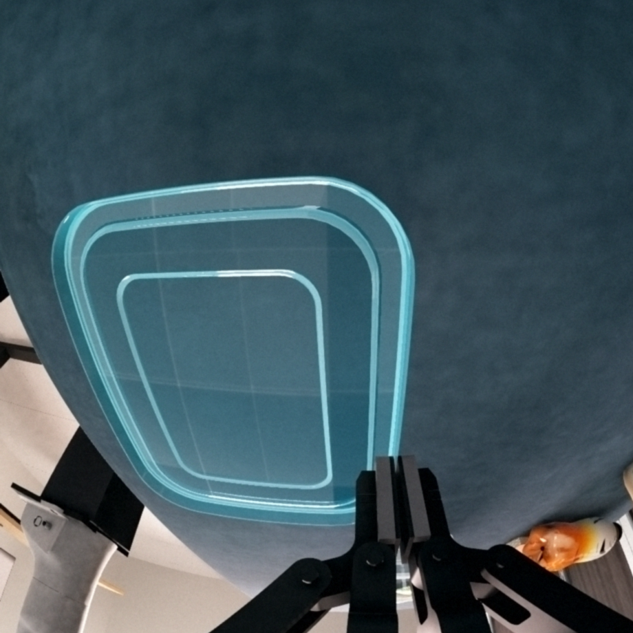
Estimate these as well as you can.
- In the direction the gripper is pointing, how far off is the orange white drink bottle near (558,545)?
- 0.059 m
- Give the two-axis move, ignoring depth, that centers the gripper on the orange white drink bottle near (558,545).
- right by 0.219 m, down by 0.255 m
